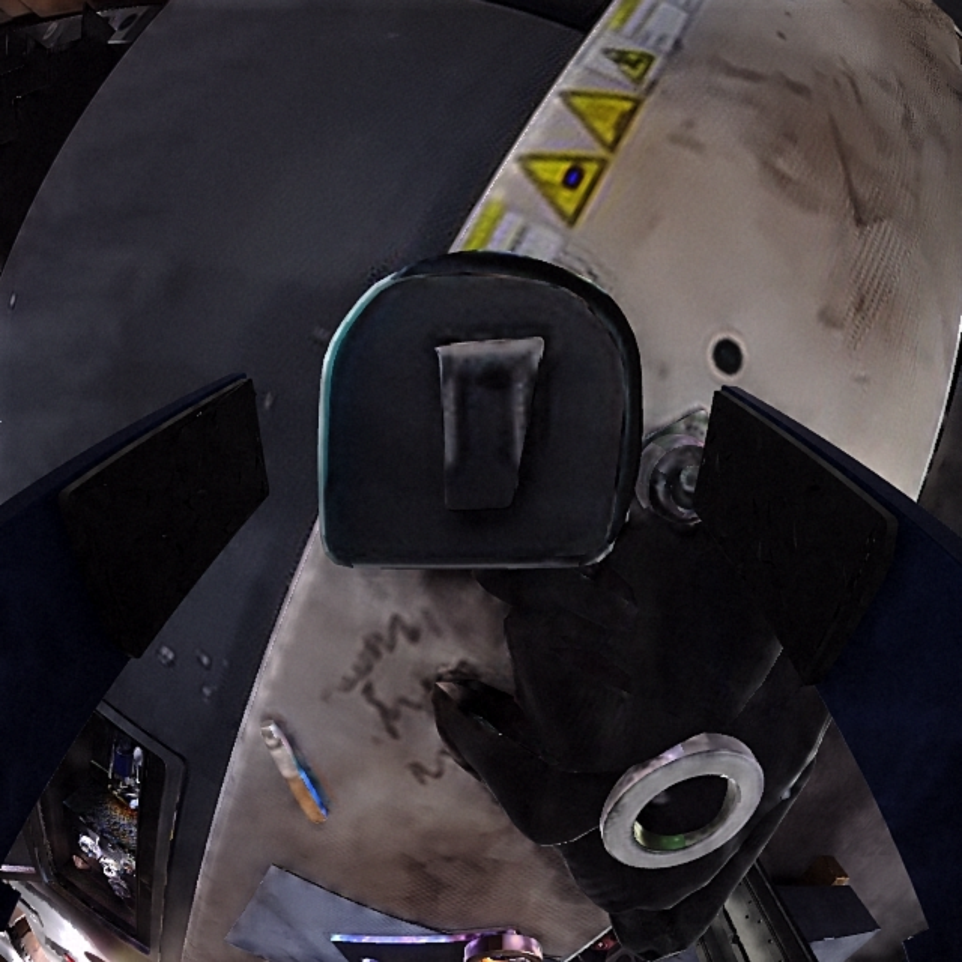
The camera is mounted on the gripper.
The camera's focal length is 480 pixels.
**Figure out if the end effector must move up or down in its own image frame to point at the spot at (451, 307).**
Up.

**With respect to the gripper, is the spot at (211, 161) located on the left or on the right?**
Left.

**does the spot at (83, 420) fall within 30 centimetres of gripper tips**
Yes.

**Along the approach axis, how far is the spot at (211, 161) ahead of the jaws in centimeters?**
10.9 centimetres.

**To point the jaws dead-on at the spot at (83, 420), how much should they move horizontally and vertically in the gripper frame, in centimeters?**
Left 18.2 centimetres; down 1.4 centimetres.

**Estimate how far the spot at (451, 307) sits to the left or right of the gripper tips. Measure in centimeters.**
Left 0.7 centimetres.

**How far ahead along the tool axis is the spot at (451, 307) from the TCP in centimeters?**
1.9 centimetres.

